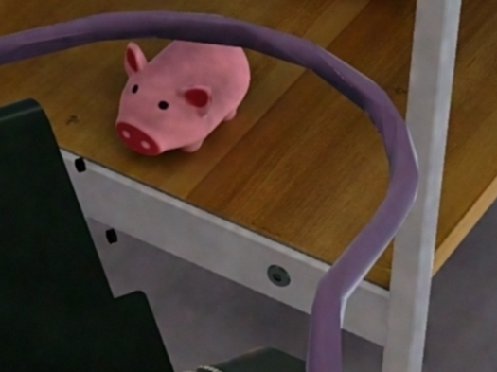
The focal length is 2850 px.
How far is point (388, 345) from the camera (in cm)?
87.1
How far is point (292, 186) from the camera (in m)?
0.894
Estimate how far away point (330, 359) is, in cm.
53.4
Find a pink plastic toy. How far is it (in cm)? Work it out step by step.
Location: (166, 116)
Edge pixels: (122, 92), (237, 106)
Span in the image = √((237 − 122)² + (106 − 92)²) = 116 px
Real span ≈ 3.8 cm
Distance from the camera = focal length × real span / span in the image = 2850 × 3.8 / 116 = 93.4 cm
